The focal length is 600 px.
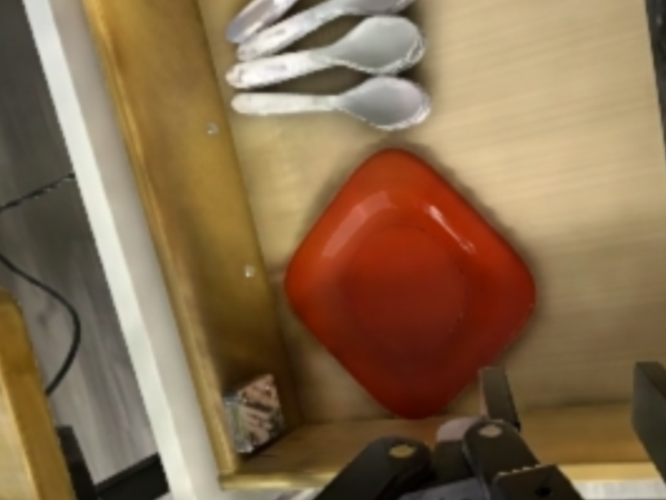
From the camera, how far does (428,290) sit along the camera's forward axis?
40.6 cm

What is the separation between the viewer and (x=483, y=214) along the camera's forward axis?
380 mm

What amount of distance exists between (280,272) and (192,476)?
154 millimetres

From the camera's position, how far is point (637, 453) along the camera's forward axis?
0.889 feet

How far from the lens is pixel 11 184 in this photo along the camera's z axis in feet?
5.936

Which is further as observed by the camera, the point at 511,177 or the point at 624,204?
the point at 511,177

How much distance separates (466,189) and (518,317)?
0.091 meters

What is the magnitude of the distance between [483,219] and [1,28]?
1656mm

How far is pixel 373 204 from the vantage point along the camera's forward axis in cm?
41.8

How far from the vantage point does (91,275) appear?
5.605ft

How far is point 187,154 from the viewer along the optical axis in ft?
1.462

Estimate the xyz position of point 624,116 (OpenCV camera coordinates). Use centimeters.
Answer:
(17.2, -7.8, 32.4)

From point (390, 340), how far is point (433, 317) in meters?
0.039

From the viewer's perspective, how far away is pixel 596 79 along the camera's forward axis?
0.331m

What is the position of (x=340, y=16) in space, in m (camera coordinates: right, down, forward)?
(0.014, -0.150, 0.421)
